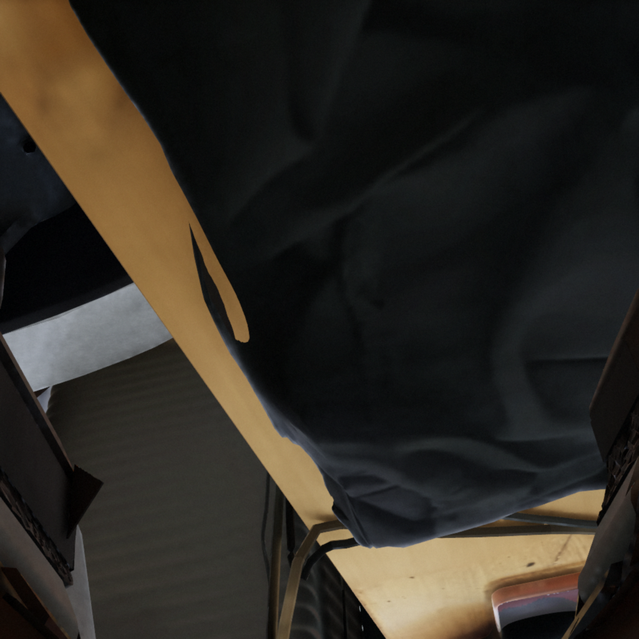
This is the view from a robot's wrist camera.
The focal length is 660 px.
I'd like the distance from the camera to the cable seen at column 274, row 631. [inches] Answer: 14.7 in
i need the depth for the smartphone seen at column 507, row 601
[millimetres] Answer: 496 mm
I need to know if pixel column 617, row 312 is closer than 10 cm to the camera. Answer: no
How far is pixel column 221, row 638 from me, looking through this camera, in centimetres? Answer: 80.8 cm
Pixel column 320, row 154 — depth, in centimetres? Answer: 17.8 cm
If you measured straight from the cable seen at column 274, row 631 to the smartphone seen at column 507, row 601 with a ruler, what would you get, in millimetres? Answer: 211 mm
